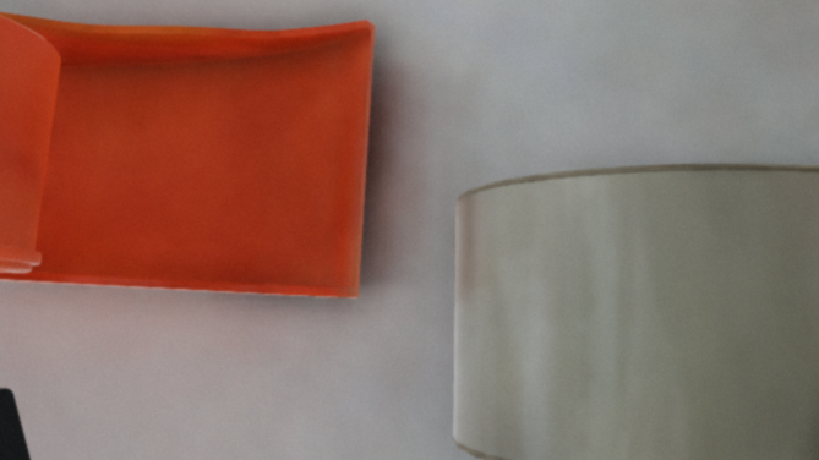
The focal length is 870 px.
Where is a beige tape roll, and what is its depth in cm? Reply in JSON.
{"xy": [642, 302], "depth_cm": 12.5}
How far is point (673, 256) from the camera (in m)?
0.124
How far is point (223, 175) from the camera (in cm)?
24.4
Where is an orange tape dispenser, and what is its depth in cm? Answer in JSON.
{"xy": [12, 136], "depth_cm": 15.8}
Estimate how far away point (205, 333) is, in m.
0.240
